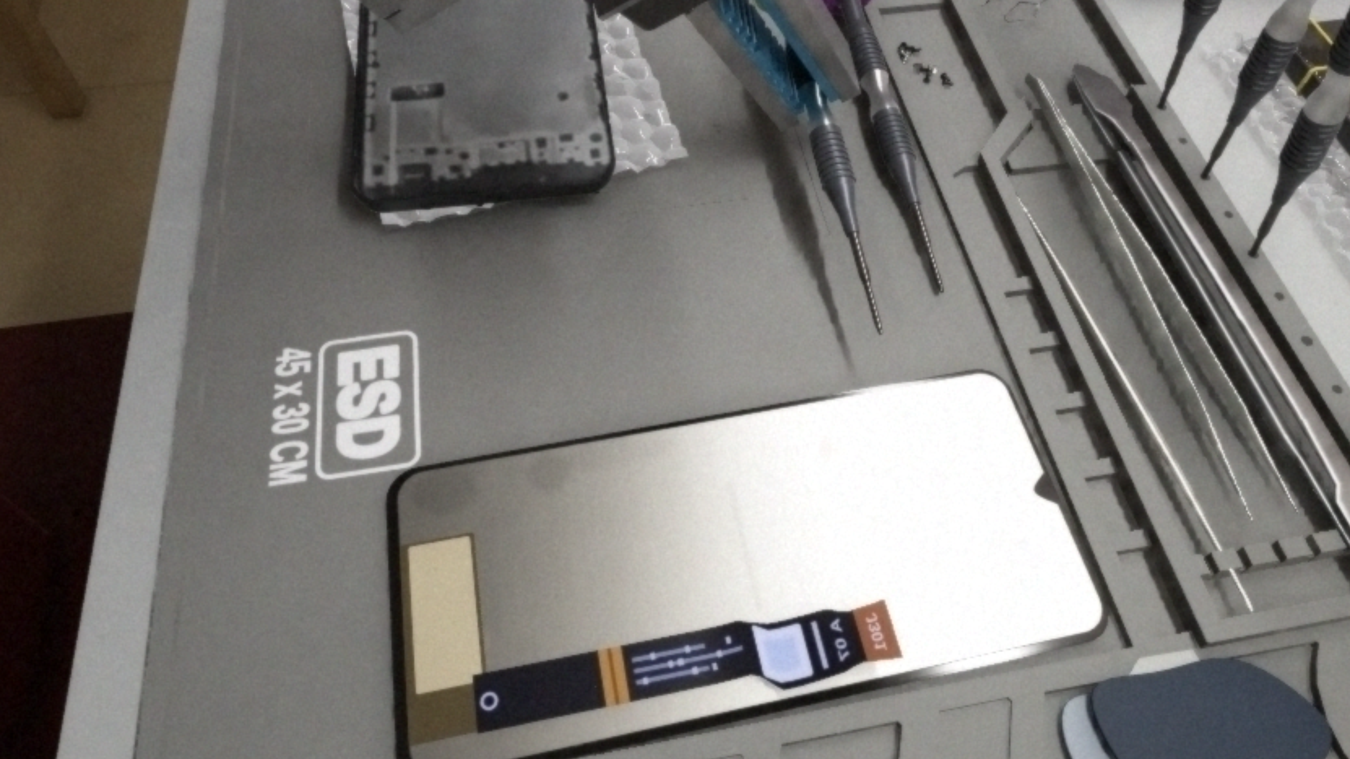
Input: Ignore everything else; how wide is the phone screen at column 869, row 594 (centimetres)? Answer in a sentence.
Output: The true width of the phone screen at column 869, row 594 is 7.1 centimetres.
Input: Length of the phone screen at column 869, row 594 (longest side) (centimetres)? Answer in a sentence.
Output: At full length, the phone screen at column 869, row 594 measures close to 15.9 centimetres.
Input: Range to the steel tweezers at column 1090, row 184 (centimetres)? Answer in a sentence.
Output: In camera coordinates, the steel tweezers at column 1090, row 184 have a depth of 30.5 centimetres.
Input: Say which is nearer to the lens: the green-capped screwdriver at column 824, row 156 or the phone screen at column 869, row 594. Answer in a sentence.
Output: In the comparison between the green-capped screwdriver at column 824, row 156 and the phone screen at column 869, row 594, the closer to the camera is the phone screen.
